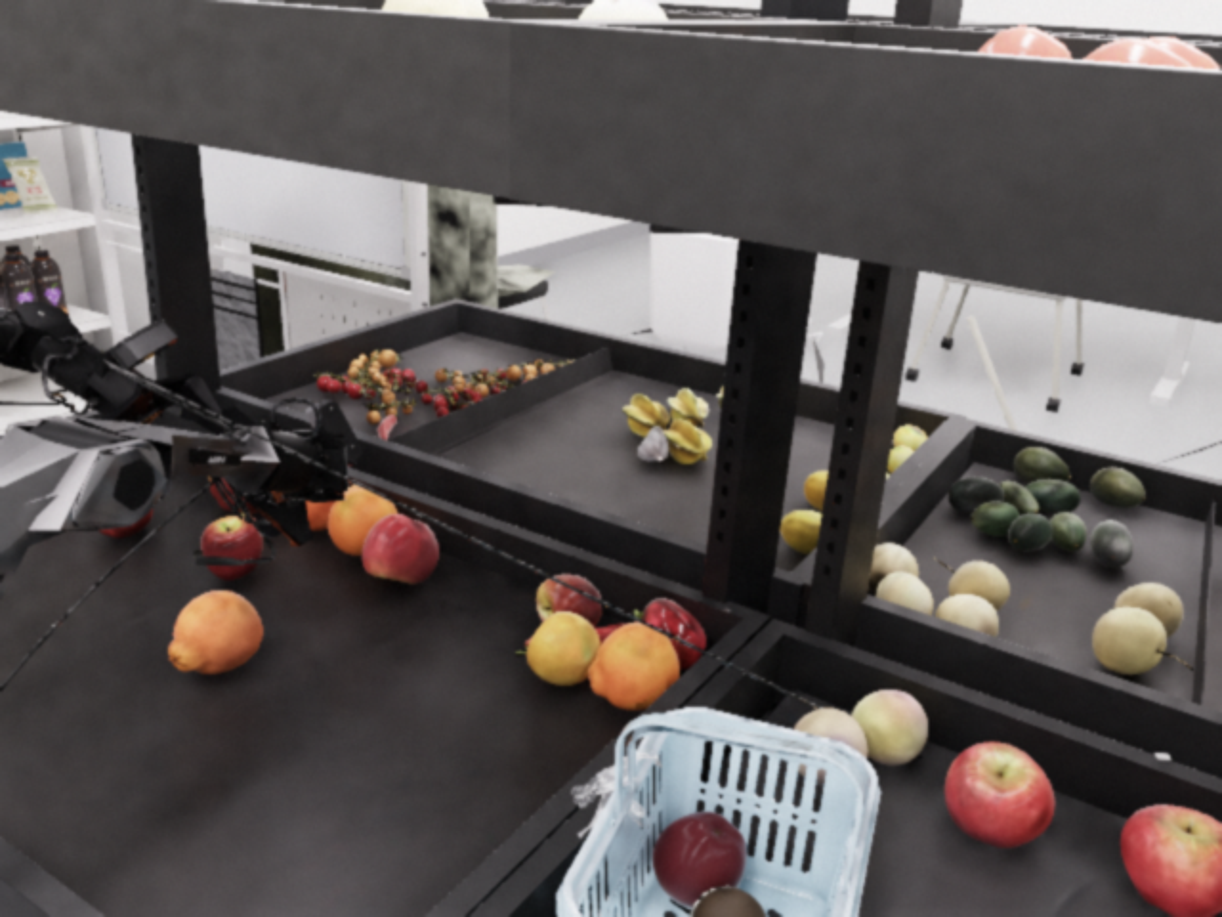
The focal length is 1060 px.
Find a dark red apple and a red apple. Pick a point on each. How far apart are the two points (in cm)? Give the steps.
Dark red apple: pixel (709, 849), depth: about 90.3 cm
Red apple: pixel (982, 774), depth: about 100.4 cm
Gap across the image: about 27.0 cm
Depth gap = 100.4 - 90.3 = 10.1 cm
Distance = sqrt(gap across the image^2 + depth gap^2) = sqrt(27.0^2 + 10.1^2) = 28.8 cm
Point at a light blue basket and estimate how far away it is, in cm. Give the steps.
Location: (831, 862)
Edge pixels: (595, 811), (877, 811)
Size in the image = 877 - 595 = 282 px
True size: about 22.3 cm
Depth = focal length * true size / size in the image = 1060 * 22.3 / 282 = 83.8 cm
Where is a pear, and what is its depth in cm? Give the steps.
Location: (1138, 646)
Edge pixels: (1142, 609), (1142, 671)
Size in the image = 671 - 609 = 62 px
True size: about 7.3 cm
Depth = focal length * true size / size in the image = 1060 * 7.3 / 62 = 124.8 cm
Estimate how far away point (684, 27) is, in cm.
72.3
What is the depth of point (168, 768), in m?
1.07
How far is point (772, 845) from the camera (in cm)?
101.4
